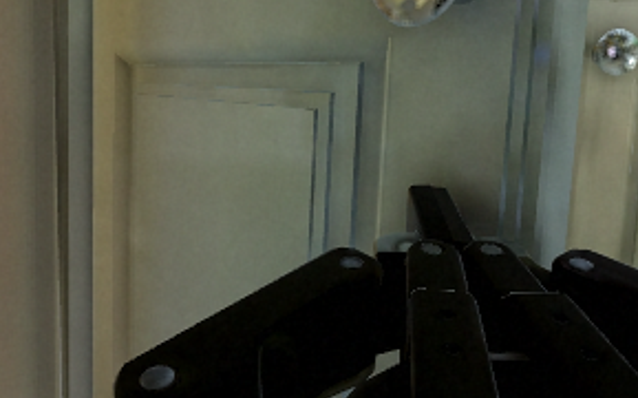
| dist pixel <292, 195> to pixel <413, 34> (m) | 0.088 |
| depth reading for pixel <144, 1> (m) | 0.338 |
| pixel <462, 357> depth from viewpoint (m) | 0.088 |
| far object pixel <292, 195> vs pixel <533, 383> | pixel <292, 195> |
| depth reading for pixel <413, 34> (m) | 0.176 |
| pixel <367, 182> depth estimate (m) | 0.210 |
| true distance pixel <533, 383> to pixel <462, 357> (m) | 0.015 |
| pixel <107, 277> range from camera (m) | 0.426 |
